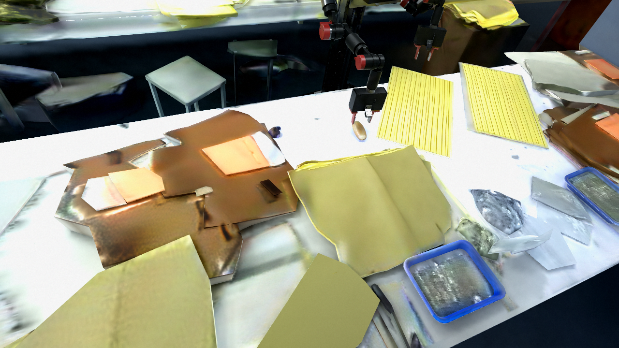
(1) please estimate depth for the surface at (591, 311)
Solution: 202 cm.
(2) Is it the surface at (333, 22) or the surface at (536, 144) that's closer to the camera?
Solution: The surface at (333, 22).
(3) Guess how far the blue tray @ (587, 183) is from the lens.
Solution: 156 cm.
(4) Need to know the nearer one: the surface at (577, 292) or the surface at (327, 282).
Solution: The surface at (327, 282).
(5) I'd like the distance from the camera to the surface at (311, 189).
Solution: 129 cm.
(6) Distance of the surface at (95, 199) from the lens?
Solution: 109 cm.
